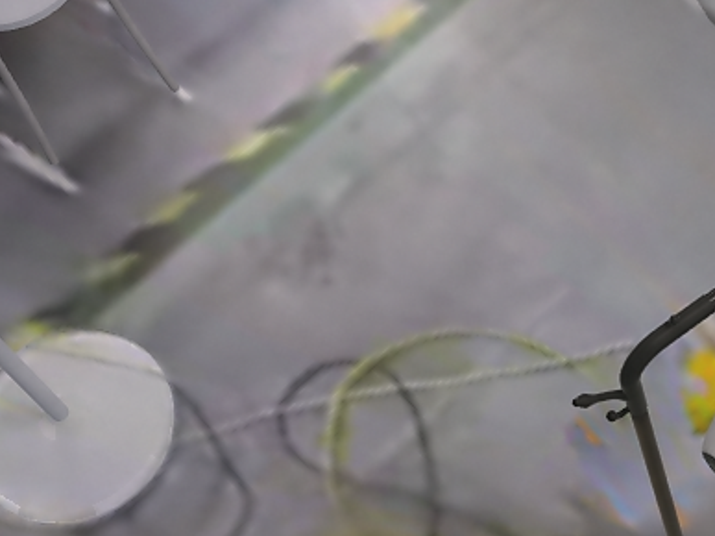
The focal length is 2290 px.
Looking through the camera, the black clothes rail at 673,326 is about 256 cm away.
Along the camera's viewing axis, pixel 497,84 is 447 cm out.
Measured point to point, pixel 470,318 and the black clothes rail at 673,326 are 170 cm apart.
Along the camera's viewing axis, pixel 629,206 is 429 cm out.
The photo places pixel 218,392 at a depth of 430 cm.
The photo places pixel 470,318 at a depth of 426 cm.
From where the picture was taken, pixel 435,487 is about 412 cm away.
